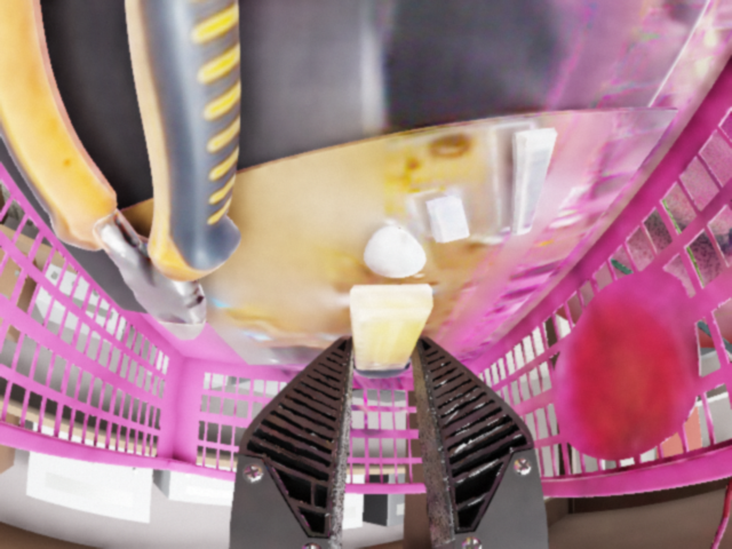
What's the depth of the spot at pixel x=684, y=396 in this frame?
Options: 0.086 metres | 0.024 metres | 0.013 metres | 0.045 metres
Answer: 0.086 metres
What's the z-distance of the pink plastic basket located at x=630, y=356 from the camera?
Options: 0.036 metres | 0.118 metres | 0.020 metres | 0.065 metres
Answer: 0.118 metres
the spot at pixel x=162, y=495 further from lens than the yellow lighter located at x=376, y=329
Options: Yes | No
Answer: Yes
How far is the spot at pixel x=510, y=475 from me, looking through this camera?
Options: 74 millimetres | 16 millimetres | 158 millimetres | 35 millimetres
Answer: 74 millimetres
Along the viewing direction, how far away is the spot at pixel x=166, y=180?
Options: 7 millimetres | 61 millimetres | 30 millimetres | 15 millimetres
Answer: 61 millimetres
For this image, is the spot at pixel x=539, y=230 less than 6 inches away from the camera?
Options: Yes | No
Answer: Yes
